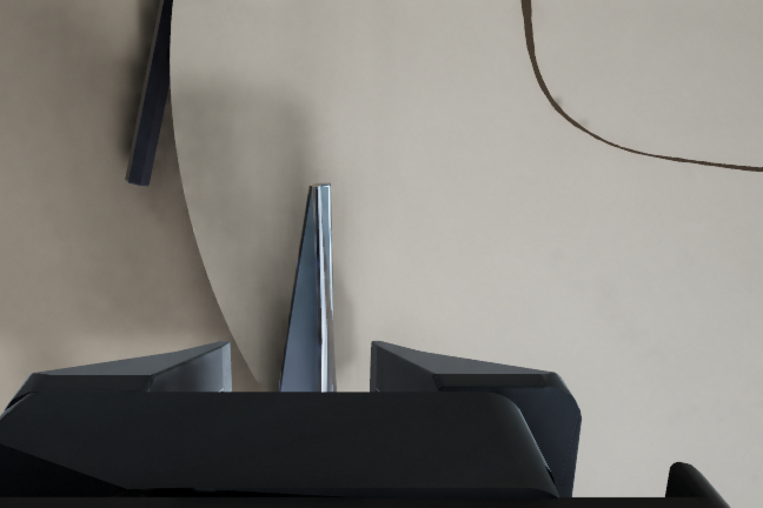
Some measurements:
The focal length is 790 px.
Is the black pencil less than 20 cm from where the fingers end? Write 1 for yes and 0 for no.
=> 1
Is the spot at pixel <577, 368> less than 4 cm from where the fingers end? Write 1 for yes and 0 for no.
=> 0
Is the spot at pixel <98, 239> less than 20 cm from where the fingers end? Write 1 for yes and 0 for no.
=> 1
